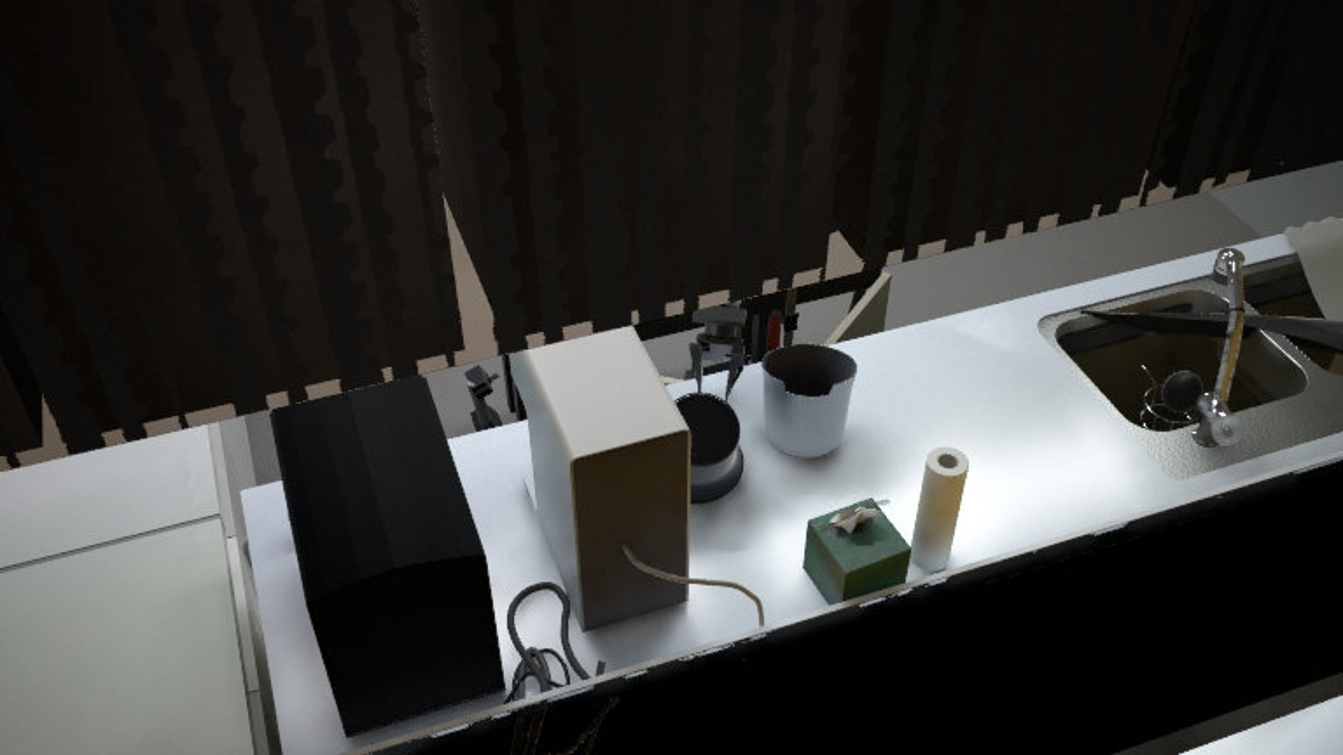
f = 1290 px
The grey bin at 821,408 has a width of 0.15 metres.
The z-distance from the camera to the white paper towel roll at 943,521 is 1.99 metres.
